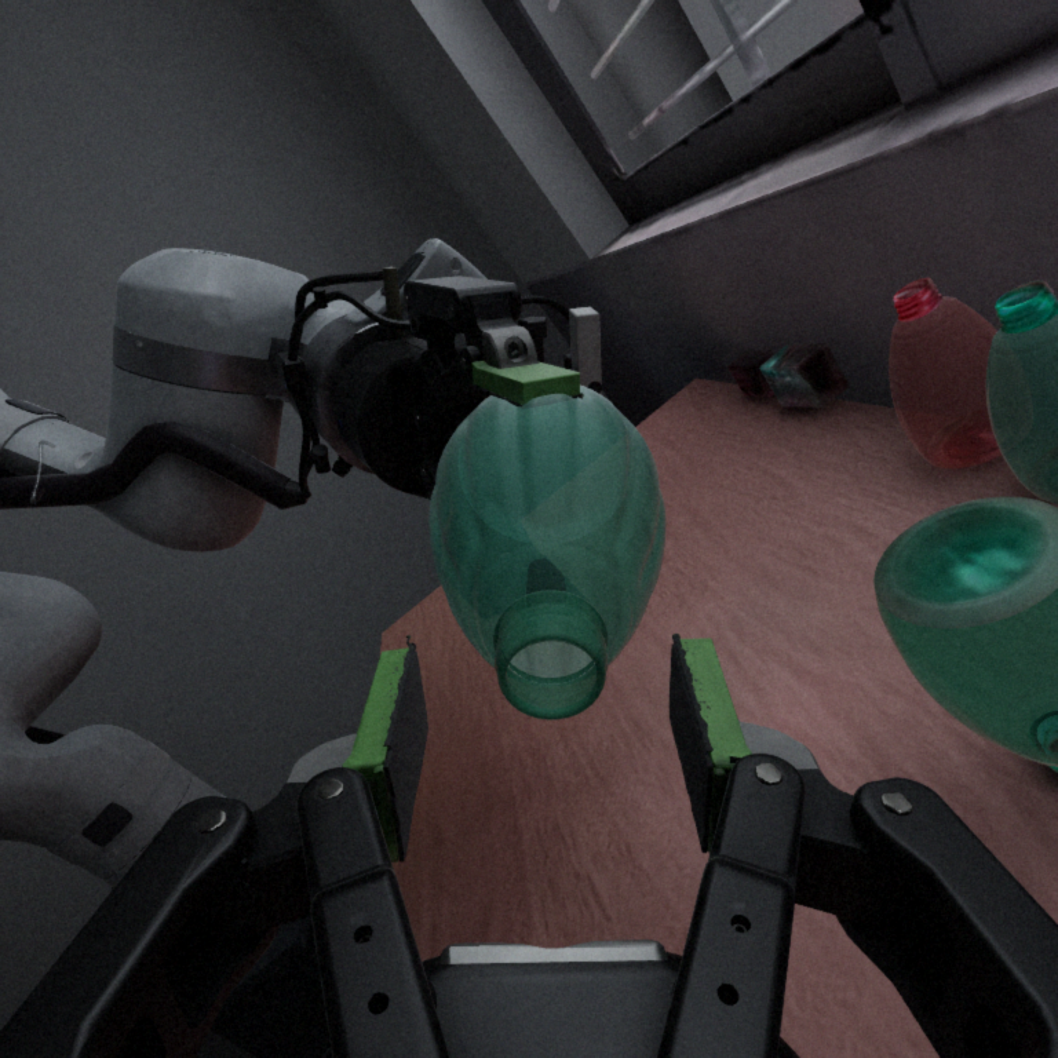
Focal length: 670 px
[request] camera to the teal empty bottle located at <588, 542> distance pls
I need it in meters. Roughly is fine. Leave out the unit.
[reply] 0.17
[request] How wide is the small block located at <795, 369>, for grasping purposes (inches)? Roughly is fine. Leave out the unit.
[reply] 3
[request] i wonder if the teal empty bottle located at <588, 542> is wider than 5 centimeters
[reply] yes
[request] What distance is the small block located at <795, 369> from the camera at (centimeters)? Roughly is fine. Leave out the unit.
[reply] 69
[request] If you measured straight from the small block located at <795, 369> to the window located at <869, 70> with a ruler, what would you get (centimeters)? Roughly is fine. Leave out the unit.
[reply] 26
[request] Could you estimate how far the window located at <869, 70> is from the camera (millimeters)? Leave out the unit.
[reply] 586
